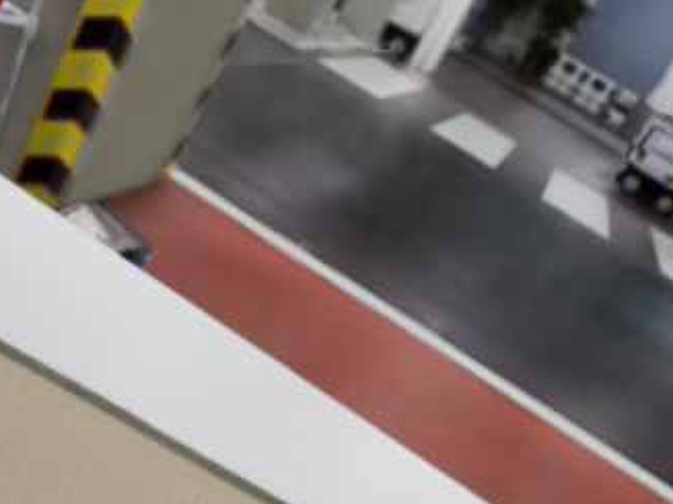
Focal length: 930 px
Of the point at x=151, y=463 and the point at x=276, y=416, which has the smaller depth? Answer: point at x=151, y=463
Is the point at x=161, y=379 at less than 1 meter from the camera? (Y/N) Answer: Y
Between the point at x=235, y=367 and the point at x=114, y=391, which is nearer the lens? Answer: point at x=114, y=391
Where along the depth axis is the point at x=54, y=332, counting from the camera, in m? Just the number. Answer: 0.428
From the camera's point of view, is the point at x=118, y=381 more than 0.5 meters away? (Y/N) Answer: N
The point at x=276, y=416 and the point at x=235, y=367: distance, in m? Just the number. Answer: 0.039
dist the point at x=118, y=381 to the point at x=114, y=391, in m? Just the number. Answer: 0.009
